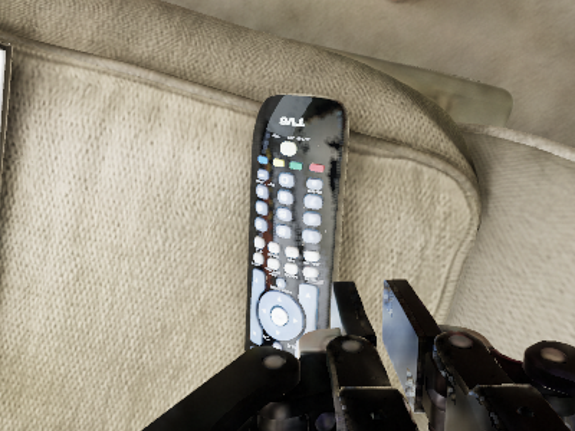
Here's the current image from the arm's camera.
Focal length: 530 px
Operator: At what distance from the camera does the spot at pixel column 285, row 101 appear? I need it in mm. Use a full sentence.
Robot: Relative to the camera, the spot at pixel column 285, row 101 sits at a depth of 246 mm.
Operator: 200 mm: is the spot at pixel column 212, row 288 farther than that from the camera?
Robot: Yes
Operator: Tell me the distance from the viewpoint to the spot at pixel column 446, row 312. I need it in mm. Use a full sentence.
Robot: Looking through the camera, the spot at pixel column 446, row 312 is about 303 mm away.
Operator: Determine the distance from the spot at pixel column 212, row 288 to the spot at pixel column 373, row 413. I need it in mm. Reply in plain English.
Robot: Straight-line distance, the spot at pixel column 212, row 288 to the spot at pixel column 373, row 413: 204 mm.
Operator: please estimate depth for the spot at pixel column 509, row 131
I need it in mm. Use a full sentence.
Robot: The spot at pixel column 509, row 131 lies at roughly 300 mm from the camera.
Operator: In terms of distance to the camera, which is greater: the spot at pixel column 373, row 413 or the spot at pixel column 281, row 183? Use a full sentence.
Robot: Of the spot at pixel column 373, row 413 and the spot at pixel column 281, row 183, the one sitting further away is the spot at pixel column 281, row 183.
Operator: What's the depth of the spot at pixel column 568, row 246 in this frame? I need it in mm. Use a full sentence.
Robot: The spot at pixel column 568, row 246 appears at a camera distance of 239 mm.
Operator: Next, the distance between the spot at pixel column 568, row 246 and the spot at pixel column 446, row 312. I need it in mm. Use a full sentence.
Robot: In the real scene, the spot at pixel column 568, row 246 and the spot at pixel column 446, row 312 are separated by 84 mm, point to point.
